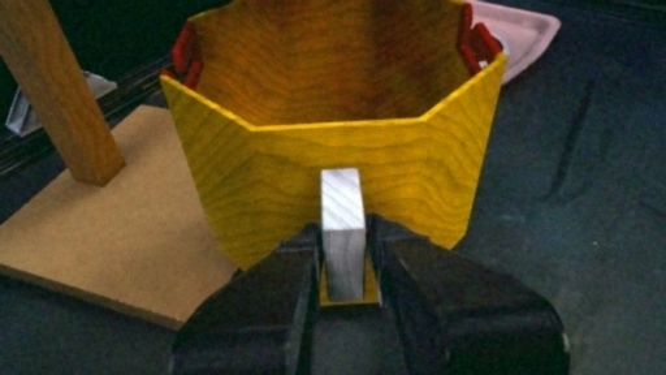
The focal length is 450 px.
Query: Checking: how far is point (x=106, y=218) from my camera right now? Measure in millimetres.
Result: 256 mm
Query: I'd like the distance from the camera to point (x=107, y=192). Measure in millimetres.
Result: 272 mm
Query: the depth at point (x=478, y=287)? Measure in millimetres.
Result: 85 mm
